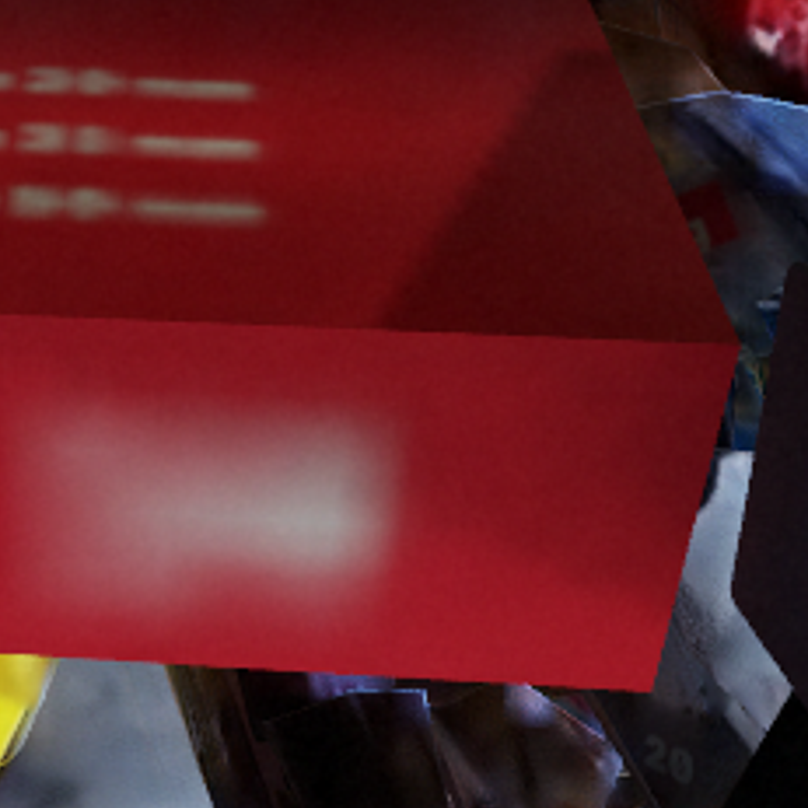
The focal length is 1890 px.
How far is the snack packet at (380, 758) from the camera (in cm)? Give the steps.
True size ≈ 8.6 cm
Edges: (291, 786), (436, 742)
Size in the image = sqrt((436 - 291)^2 + (786 - 742)^2) = 152 px
Distance from the camera = focal length * true size / size in the image = 1890 * 8.6 / 152 = 106.9 cm
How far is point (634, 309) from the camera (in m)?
0.092
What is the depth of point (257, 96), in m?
0.109
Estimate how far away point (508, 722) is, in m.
1.062
